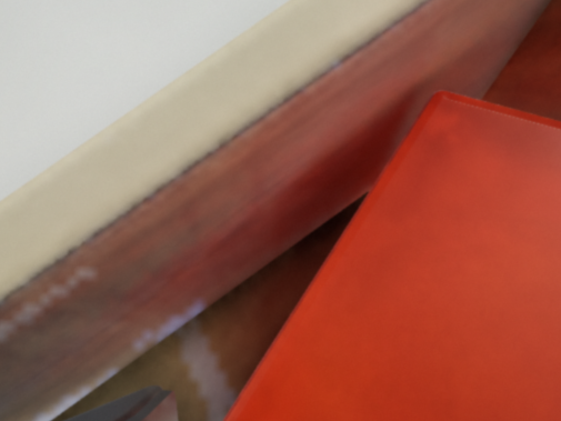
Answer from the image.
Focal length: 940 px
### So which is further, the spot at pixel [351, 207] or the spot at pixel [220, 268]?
spot at pixel [351, 207]

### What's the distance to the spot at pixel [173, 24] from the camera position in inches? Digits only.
4.7

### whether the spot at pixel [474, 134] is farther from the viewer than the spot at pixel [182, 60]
Nope

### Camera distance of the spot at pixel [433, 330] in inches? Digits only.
2.7

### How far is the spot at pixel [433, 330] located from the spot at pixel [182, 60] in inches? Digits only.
2.4

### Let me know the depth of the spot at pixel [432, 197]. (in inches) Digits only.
2.8

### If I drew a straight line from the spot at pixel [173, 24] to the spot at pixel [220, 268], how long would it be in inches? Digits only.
1.7

